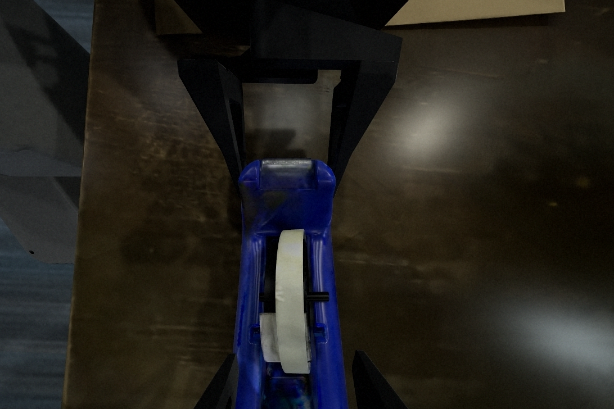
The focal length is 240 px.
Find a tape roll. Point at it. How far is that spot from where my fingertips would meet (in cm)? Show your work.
Where the fingertips would meet: pixel (295, 360), depth ≈ 10.5 cm
Tape roll: pixel (292, 351), depth ≈ 10.7 cm
Ahead = object depth − fingertip depth = 10.7 − 10.5 = 0.2 cm
Right of the fingertips ≈ -0.1 cm
Down from the fingertips ≈ -0.3 cm
Straight-line distance = √(ahead² + right² + down²) = √(0.2² + (-0.1)² + (-0.3)²) = 0.4 cm
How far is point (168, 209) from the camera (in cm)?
22.4
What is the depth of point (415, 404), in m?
0.228
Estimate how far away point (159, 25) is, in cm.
21.8
